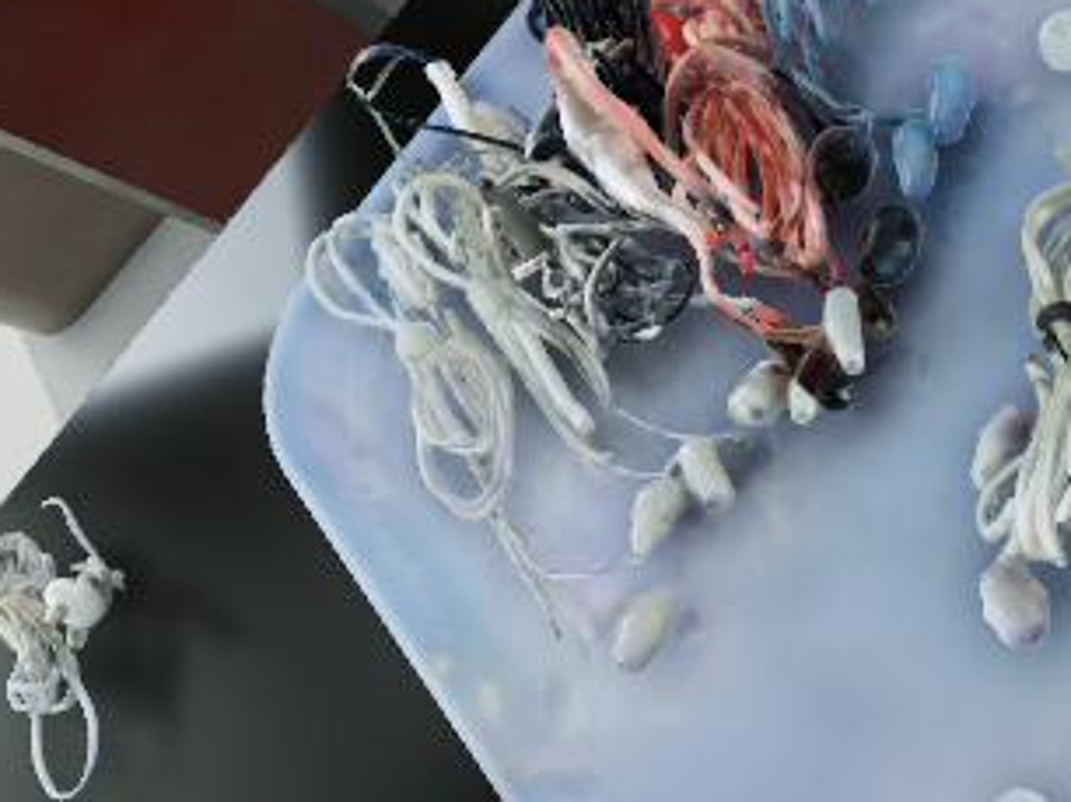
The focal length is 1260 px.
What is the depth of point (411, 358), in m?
0.279
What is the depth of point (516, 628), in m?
0.269
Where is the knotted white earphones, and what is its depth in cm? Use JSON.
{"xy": [19, 597], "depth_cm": 32.1}
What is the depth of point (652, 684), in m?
0.250
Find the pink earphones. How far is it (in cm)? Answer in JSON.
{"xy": [694, 50], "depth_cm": 24.8}
